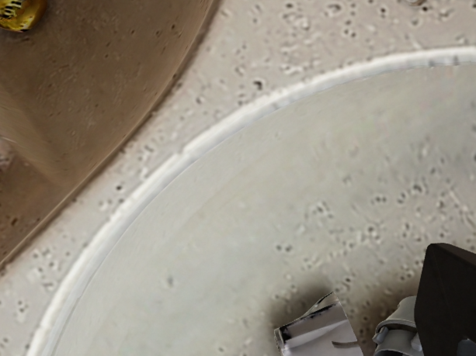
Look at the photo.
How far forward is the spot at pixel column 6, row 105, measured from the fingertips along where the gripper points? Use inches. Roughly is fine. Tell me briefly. Roughly 15 in ahead of the tips.
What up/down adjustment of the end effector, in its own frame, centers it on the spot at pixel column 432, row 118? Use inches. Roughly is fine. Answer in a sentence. The TCP, moving up or down in the tool frame to center on the spot at pixel column 432, row 118, needs to go 4 in down.
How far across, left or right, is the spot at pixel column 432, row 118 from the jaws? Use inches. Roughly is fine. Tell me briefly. Probably 6 in to the right.
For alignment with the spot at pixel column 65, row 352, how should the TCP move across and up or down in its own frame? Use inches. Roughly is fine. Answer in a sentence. You'd go 2 in to the left and 7 in down.
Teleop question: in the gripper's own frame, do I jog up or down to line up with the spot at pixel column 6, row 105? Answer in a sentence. To aim directly at the spot at pixel column 6, row 105, the end effector must shift, in its own frame, down.
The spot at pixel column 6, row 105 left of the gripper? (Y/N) Y
